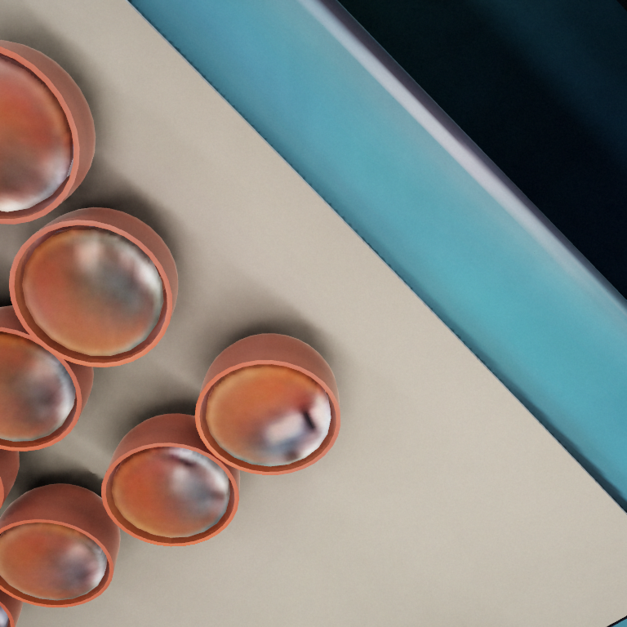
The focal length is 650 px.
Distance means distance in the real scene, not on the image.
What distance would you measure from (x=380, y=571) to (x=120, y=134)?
0.245m

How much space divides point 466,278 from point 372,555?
0.510 ft

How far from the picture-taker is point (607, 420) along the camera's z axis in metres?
0.294

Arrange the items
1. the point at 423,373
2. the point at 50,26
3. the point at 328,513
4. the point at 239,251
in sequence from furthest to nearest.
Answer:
the point at 328,513, the point at 423,373, the point at 239,251, the point at 50,26

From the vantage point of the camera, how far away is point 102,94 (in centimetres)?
23.0

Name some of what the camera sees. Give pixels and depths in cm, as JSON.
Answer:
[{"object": "orange hemispherical shell", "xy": [270, 390], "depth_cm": 24.3}]

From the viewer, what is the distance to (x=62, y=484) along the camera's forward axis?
0.298 metres

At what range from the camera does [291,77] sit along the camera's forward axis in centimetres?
23.0

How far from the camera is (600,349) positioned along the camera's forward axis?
27.8 cm

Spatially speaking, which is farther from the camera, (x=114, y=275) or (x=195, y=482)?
(x=195, y=482)

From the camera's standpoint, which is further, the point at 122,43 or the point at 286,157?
the point at 286,157

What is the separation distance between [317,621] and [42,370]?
0.211 meters

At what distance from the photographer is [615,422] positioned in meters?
0.295

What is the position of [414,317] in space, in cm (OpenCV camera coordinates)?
(4.2, 0.2, 26.8)

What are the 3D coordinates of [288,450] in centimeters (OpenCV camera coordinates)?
(-1.0, 5.4, 25.6)

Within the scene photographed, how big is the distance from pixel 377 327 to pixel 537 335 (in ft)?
0.226

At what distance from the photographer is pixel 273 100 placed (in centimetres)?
23.3

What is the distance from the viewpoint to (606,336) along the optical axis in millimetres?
275
